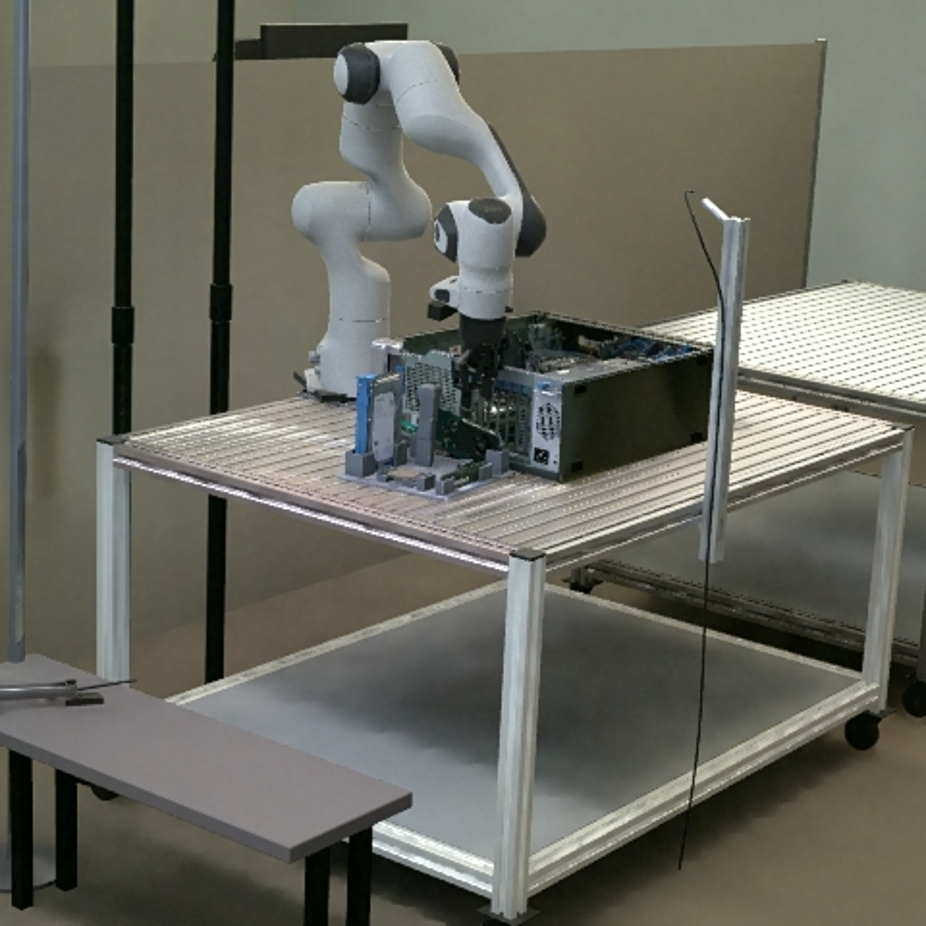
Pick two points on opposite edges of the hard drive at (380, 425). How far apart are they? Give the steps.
Actual size ≈ 15.0 cm
Opposite edges: (380, 374), (380, 464)
Size in pixels = 464 - 374 = 90 px
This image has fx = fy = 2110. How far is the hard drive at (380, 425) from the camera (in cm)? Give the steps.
Depth = focal length * actual size / size in pixels = 2110 * 15.0 / 90 = 351.7 cm
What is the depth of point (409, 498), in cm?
330.9
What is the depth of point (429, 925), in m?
3.341
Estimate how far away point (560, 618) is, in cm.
435.9
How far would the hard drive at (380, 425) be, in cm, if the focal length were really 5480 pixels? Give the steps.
Depth = focal length * actual size / size in pixels = 5480 * 15.0 / 90 = 913.3 cm
